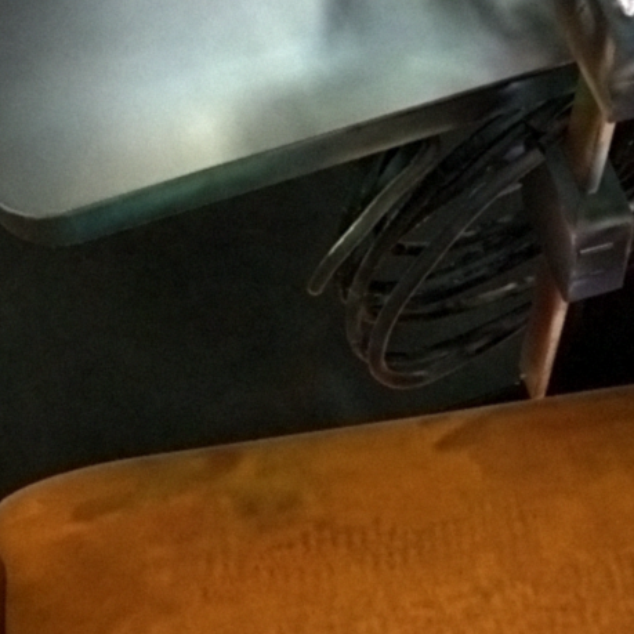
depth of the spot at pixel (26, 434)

approx. 1149 mm

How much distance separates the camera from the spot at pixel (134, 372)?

approx. 1164 mm

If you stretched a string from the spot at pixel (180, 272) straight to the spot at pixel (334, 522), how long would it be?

approx. 564 mm

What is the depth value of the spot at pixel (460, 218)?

approx. 421 mm

